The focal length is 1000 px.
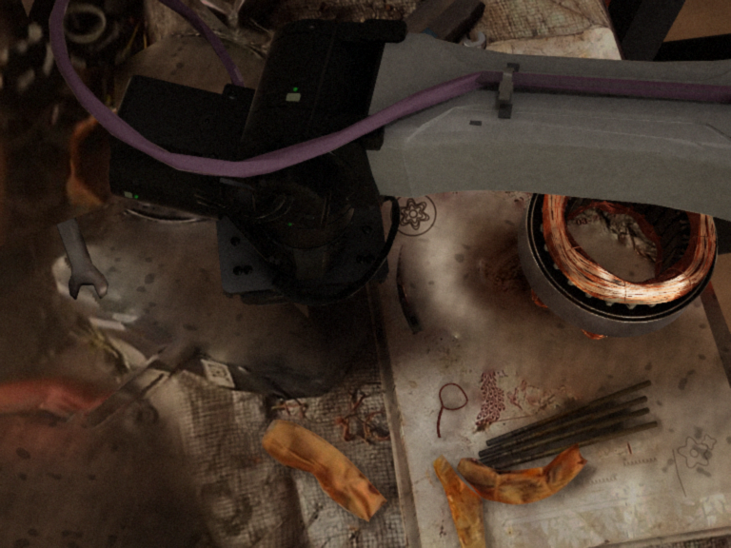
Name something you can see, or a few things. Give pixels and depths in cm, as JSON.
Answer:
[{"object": "thin dark grey rods", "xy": [583, 430], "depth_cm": 67.4}, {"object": "curved orange strip", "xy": [338, 475], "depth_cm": 66.8}, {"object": "open-end wrench", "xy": [79, 272], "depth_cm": 71.1}, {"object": "grey stator", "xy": [687, 269], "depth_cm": 63.9}, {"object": "long yellow-orange strip", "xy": [470, 524], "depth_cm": 64.7}]

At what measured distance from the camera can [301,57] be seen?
17.64 inches

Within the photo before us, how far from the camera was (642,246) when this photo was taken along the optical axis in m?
0.737

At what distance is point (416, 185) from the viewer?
1.483 ft

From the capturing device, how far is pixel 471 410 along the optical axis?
679 mm

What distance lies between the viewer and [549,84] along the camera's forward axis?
0.412 meters

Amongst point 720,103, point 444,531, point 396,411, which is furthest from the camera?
point 396,411

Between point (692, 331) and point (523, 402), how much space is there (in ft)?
0.449

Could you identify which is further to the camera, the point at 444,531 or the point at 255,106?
the point at 444,531

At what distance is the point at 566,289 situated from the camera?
0.659 meters

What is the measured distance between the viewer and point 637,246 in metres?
0.737

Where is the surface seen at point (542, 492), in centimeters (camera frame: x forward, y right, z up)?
(65.8, 11.6, -14.4)

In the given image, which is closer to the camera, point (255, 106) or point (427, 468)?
point (255, 106)

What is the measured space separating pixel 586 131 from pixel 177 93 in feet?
0.686

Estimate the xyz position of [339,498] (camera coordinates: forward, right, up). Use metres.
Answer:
(0.660, -0.017, -0.148)

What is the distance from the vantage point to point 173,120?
49.5 cm

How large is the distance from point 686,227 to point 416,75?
0.321 meters

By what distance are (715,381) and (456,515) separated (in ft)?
0.686
